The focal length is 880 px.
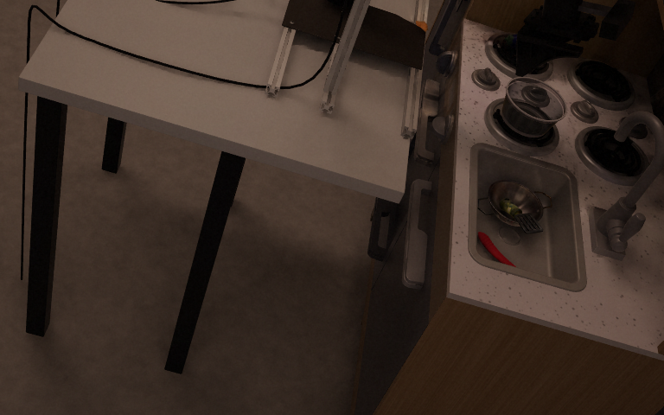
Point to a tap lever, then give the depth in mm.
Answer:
[633, 226], 1280 mm

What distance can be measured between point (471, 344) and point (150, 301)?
76.7cm

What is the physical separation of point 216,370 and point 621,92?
0.94 metres

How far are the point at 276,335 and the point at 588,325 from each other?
76.0 cm

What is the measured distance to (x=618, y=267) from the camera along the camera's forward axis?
1.34m

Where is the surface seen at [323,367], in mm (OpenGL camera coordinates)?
(-17, -328, -1805)

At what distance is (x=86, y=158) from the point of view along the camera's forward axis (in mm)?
2003

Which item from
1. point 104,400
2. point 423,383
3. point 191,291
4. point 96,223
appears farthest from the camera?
point 96,223

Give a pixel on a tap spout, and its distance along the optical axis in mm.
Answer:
[658,158], 1261 mm

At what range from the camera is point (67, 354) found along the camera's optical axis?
1.67 m

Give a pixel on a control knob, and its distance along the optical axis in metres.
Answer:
(439,127), 1.535 metres

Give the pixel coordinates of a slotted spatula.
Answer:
[506, 203]

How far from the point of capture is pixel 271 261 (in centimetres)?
195.4

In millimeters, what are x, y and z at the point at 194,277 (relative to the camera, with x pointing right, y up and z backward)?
(-233, -117, -1487)

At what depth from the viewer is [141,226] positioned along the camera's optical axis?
1.92m

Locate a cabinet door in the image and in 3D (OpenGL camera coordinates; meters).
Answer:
(391, 344), at (0.100, -0.232, -1.492)

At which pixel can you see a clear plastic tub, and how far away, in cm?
[544, 98], 150.3 cm

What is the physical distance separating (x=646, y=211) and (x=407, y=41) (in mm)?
483

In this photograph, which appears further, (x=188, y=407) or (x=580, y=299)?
(x=188, y=407)

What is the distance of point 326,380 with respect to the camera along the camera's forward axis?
1786 millimetres

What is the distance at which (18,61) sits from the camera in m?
2.15

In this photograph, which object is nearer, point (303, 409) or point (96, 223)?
point (303, 409)

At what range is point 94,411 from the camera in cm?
160.4
